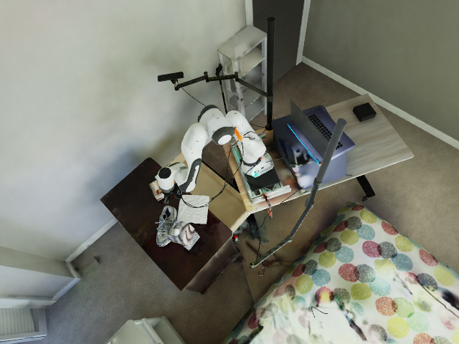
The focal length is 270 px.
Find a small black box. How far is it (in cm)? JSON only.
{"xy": [366, 109], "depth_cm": 202.1}
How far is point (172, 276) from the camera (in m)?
1.722
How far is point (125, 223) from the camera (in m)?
1.914
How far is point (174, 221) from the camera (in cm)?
160.8
